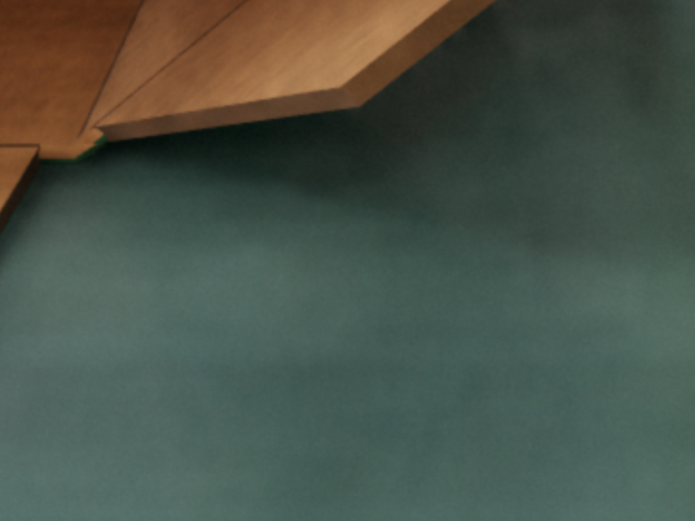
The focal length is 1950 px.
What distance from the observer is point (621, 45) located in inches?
10.23

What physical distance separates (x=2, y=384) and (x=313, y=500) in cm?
3.7

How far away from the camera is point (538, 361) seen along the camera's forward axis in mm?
194

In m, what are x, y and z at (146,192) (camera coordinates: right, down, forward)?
(-0.023, -0.008, 0.229)

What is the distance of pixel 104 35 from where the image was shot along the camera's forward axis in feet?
0.861

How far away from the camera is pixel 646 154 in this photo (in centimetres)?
23.2

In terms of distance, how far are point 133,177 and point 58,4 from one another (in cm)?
4.9

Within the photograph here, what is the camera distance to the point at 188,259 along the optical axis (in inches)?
8.47

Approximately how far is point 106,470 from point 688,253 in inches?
2.69

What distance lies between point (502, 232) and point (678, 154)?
1.12 inches

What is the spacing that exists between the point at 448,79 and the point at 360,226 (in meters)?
0.040

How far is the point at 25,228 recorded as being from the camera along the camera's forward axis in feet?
0.731

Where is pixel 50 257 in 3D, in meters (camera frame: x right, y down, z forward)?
(-0.032, 0.000, 0.217)

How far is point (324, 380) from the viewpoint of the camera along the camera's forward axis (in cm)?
19.3

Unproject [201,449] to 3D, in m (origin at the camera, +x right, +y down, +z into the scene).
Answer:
(-0.013, 0.017, 0.184)

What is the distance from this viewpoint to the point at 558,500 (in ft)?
0.570

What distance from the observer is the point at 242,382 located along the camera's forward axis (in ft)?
0.635

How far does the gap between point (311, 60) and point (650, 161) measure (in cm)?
6.0
